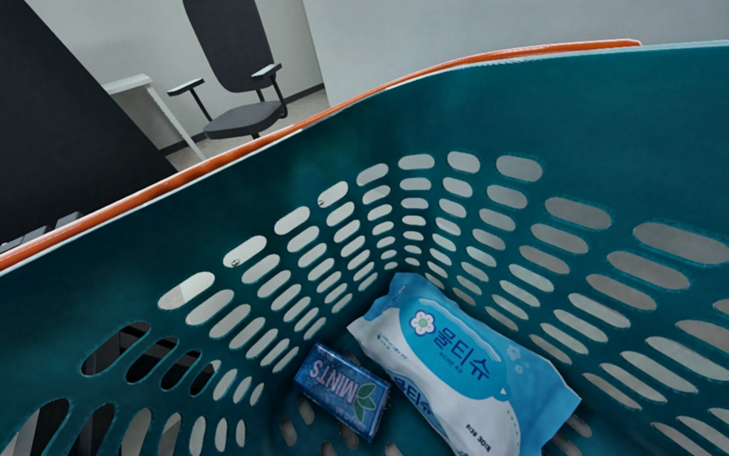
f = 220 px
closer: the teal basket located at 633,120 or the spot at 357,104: The teal basket located at 633,120.
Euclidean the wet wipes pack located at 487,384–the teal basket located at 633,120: 6.0 inches.
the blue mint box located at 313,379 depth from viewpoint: 7.4 inches.
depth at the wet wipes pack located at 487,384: 5.5 inches.
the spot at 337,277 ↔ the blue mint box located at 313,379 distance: 4.5 inches.
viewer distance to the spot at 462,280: 9.8 inches.
